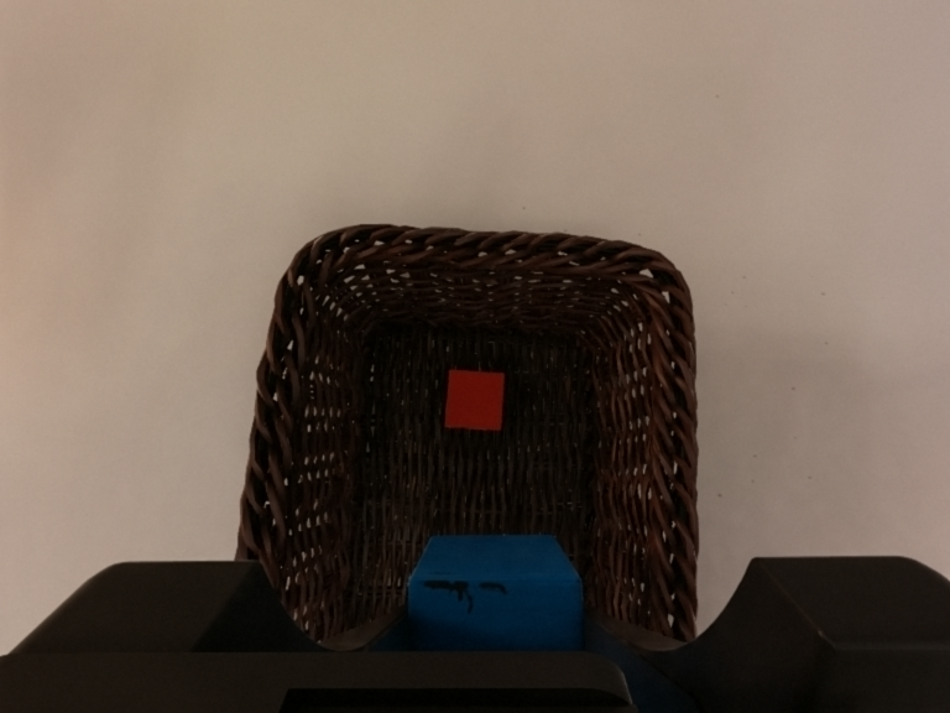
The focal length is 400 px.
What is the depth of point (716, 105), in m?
0.277
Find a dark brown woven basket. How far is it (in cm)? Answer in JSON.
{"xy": [471, 452], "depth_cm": 22.8}
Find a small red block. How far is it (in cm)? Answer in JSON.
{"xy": [483, 397], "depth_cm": 20.5}
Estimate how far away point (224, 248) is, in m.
0.268
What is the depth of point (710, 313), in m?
0.255
